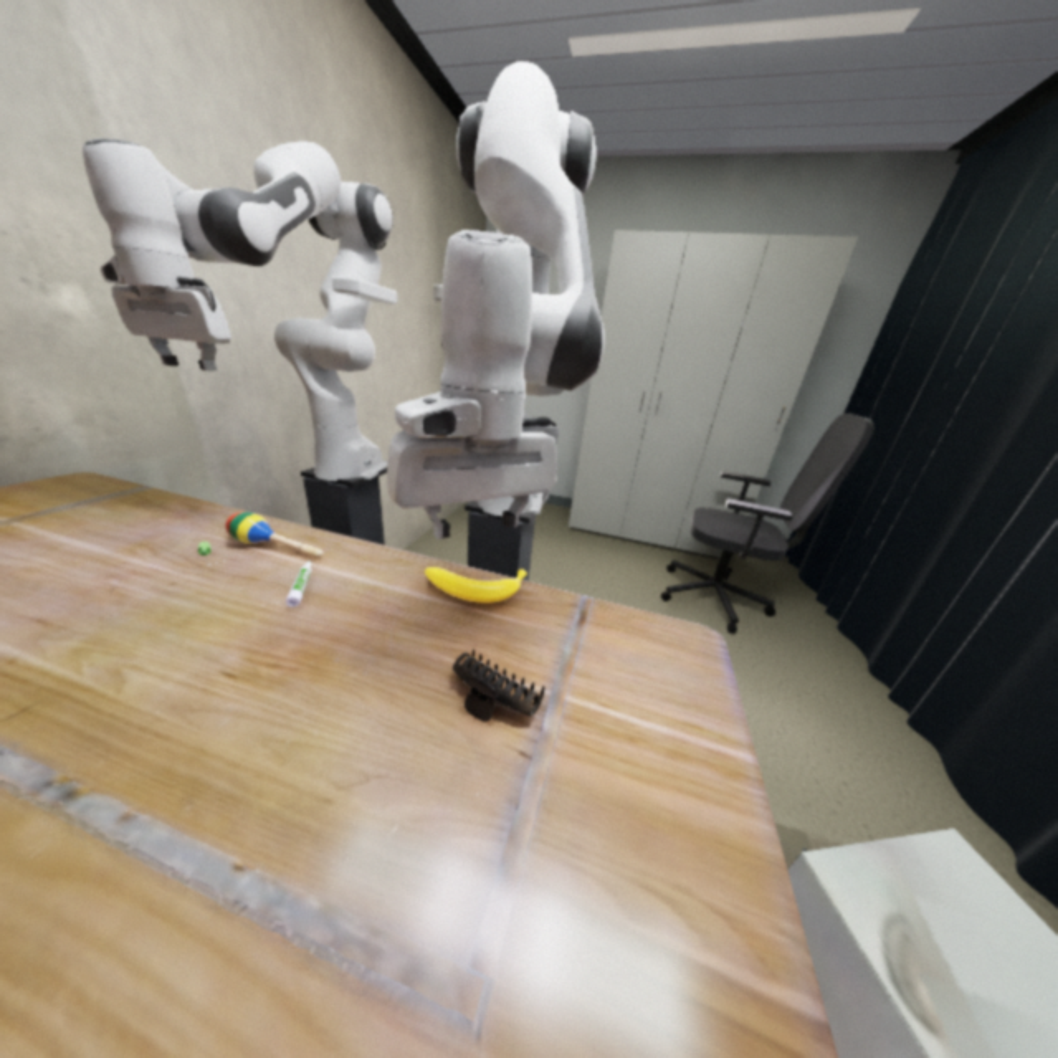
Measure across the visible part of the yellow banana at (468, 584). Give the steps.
Actual span ≈ 13.6 cm
Opposite edges: (435, 583), (519, 586)
Span in pixels = sqrt((519 - 435)^2 + (586 - 583)^2) = 84 px
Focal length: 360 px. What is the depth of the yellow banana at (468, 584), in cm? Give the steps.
Distance = focal length * actual span / span in pixels = 360 * 13.6 / 84 = 58.3 cm
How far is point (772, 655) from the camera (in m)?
1.804
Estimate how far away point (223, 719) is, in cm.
37.4
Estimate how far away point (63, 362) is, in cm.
85.4
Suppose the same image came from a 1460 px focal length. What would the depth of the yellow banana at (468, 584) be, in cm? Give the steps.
Distance = focal length * actual span / span in pixels = 1460 * 13.6 / 84 = 236.4 cm
